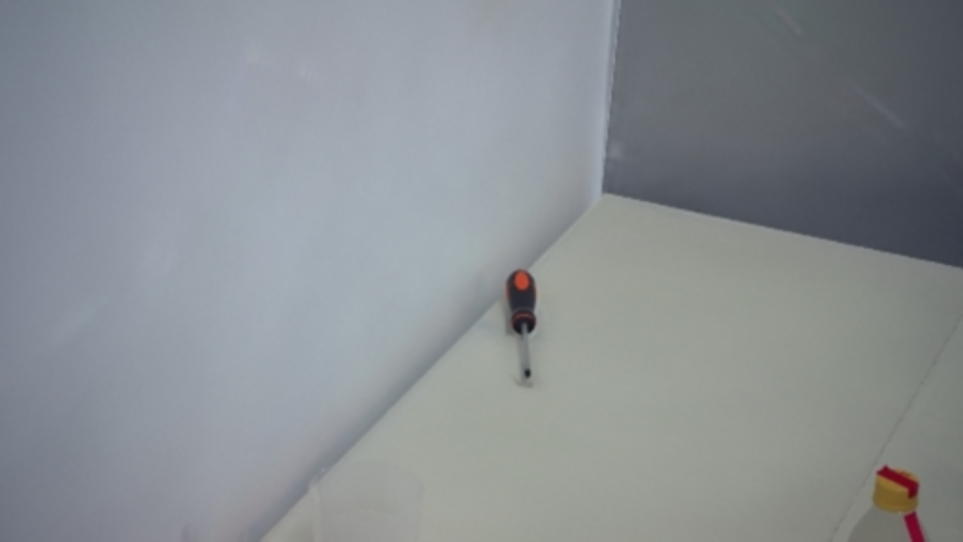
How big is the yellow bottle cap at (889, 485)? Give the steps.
Physical size: about 2.9 cm
Opposite edges: (874, 482), (917, 491)
Apparent size = sqrt((917 - 874)^2 + (491 - 482)^2) = 44 px
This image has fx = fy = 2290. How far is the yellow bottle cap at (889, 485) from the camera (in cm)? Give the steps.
Distance from the camera = focal length * physical size / apparent size = 2290 * 2.9 / 44 = 150.9 cm
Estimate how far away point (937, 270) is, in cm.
221.3
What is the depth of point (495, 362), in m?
2.020
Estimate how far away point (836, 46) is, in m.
2.269
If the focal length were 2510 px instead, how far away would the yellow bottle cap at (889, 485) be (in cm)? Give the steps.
Distance from the camera = focal length * physical size / apparent size = 2510 * 2.9 / 44 = 165.4 cm
